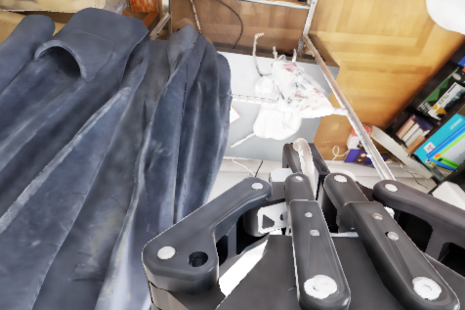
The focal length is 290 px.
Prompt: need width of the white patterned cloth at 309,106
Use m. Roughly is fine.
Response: 0.20 meters

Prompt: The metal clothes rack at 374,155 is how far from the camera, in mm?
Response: 712 millimeters

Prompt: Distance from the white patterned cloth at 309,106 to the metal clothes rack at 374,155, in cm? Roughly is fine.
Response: 24 centimeters

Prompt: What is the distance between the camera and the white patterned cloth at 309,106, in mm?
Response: 864 millimeters

